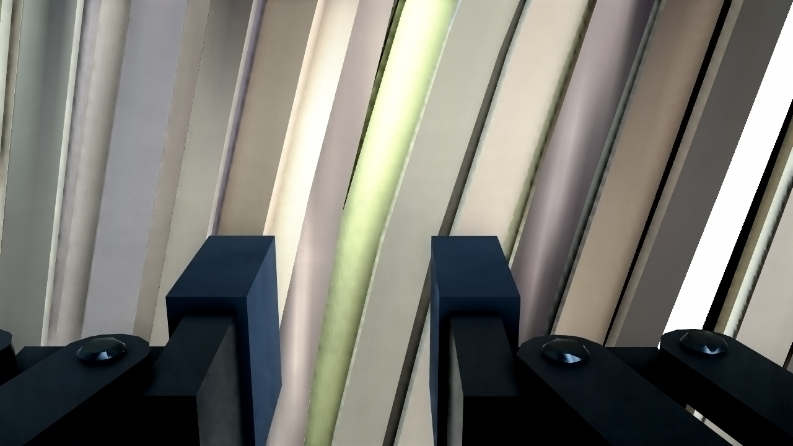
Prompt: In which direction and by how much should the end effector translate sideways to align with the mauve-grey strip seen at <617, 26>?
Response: right: 4 cm

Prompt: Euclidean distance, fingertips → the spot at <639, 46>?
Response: about 7 cm

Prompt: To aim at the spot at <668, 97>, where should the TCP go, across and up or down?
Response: right: 5 cm; up: 2 cm

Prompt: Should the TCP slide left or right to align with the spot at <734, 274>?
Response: right

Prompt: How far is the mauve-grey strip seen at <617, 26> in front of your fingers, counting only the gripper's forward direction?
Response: about 4 cm

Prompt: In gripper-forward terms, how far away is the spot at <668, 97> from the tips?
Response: about 4 cm

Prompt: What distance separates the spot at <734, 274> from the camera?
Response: about 14 cm

